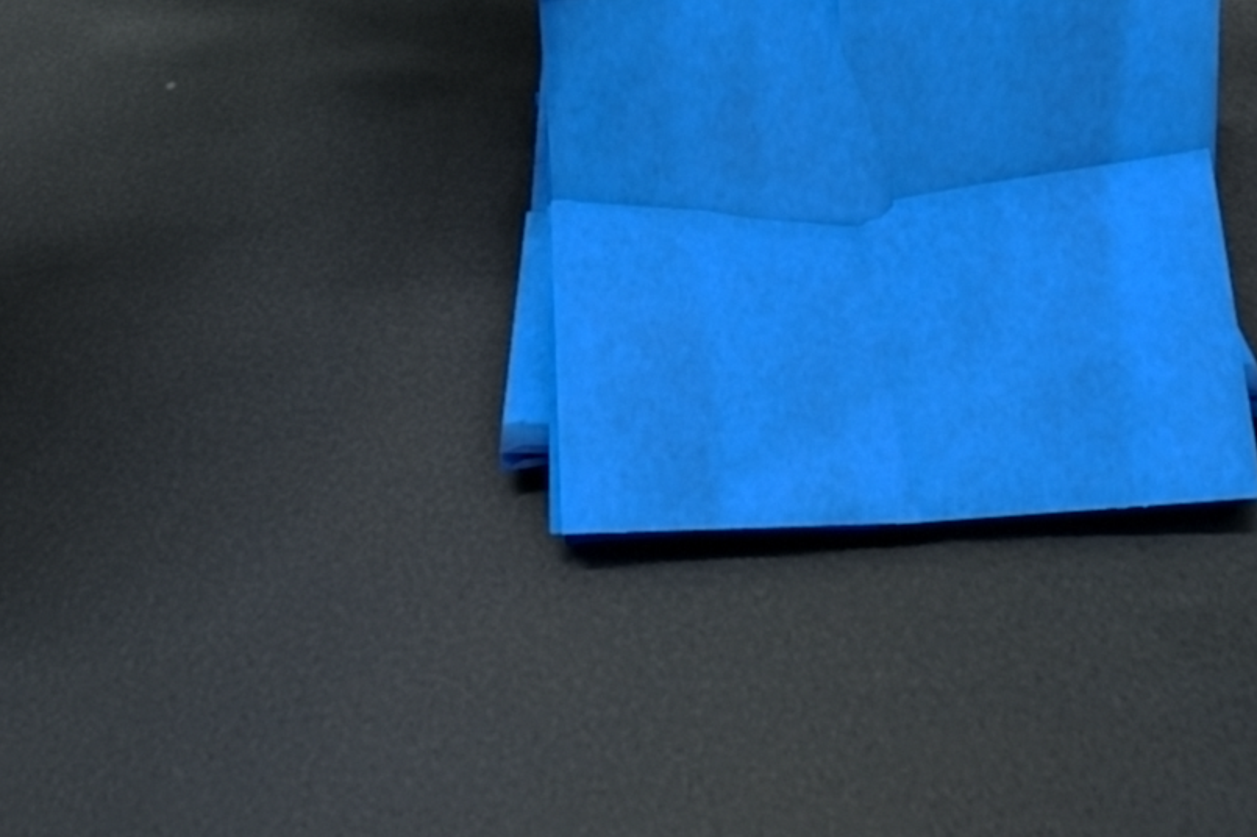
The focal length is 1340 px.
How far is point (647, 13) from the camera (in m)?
0.325
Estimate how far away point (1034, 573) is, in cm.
31.1
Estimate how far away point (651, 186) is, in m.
0.334
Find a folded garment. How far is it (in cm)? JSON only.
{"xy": [918, 97], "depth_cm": 31.9}
